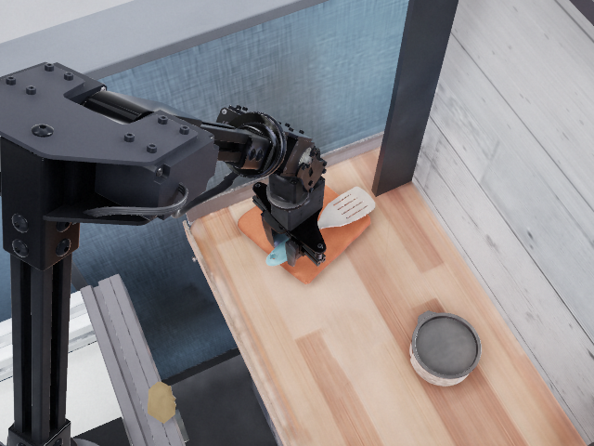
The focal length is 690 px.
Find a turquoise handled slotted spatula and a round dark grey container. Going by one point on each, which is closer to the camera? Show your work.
Turquoise handled slotted spatula: at (341, 219), depth ≈ 73.9 cm
Round dark grey container: at (450, 356), depth ≈ 66.5 cm
Comparison: 66.5 < 73.9
Answer: round dark grey container
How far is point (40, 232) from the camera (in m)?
0.299
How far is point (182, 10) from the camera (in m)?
0.595
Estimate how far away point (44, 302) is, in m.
0.326
